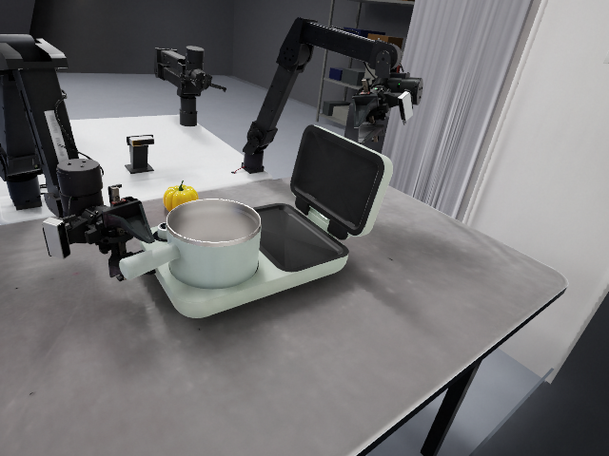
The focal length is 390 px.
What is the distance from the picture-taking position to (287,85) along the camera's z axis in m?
1.065

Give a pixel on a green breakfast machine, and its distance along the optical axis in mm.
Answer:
[307, 247], 791 mm

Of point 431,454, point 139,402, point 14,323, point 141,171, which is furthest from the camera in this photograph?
point 431,454

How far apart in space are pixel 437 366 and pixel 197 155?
999mm

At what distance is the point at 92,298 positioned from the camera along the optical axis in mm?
655

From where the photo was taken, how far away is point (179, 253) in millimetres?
607

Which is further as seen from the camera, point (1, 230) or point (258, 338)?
point (1, 230)

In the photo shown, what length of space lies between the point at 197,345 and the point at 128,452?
0.173 m

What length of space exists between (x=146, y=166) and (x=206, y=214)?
0.522 metres

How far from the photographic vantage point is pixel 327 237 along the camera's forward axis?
0.820 metres

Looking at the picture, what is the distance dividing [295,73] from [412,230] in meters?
0.531

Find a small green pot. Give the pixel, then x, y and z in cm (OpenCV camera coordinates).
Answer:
(215, 226), at (-17.0, -0.3, 74.0)

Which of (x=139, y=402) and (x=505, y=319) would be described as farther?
(x=505, y=319)

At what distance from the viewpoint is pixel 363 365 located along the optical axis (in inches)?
23.53

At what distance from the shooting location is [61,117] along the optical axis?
25.60 inches

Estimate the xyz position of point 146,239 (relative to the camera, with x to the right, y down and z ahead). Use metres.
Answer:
(-0.232, 0.017, 0.567)

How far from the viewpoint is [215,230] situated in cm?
74.4

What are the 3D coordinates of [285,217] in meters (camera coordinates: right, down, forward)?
(-0.043, -0.025, 0.896)

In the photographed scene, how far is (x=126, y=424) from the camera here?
0.472 m
